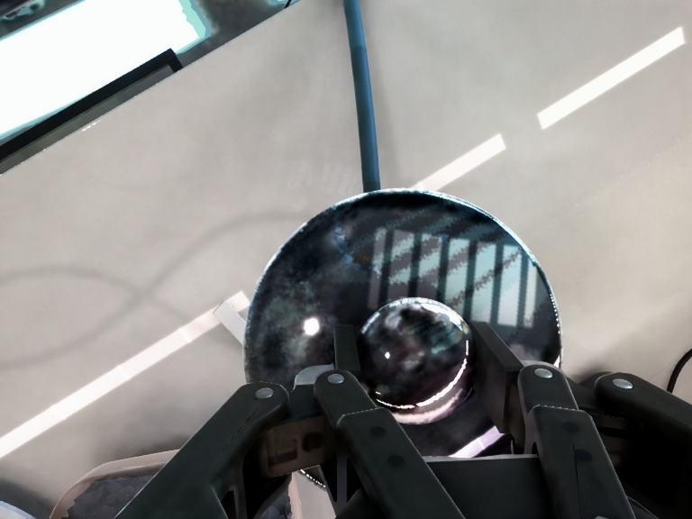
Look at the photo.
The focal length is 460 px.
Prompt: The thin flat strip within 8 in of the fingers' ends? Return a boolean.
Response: True

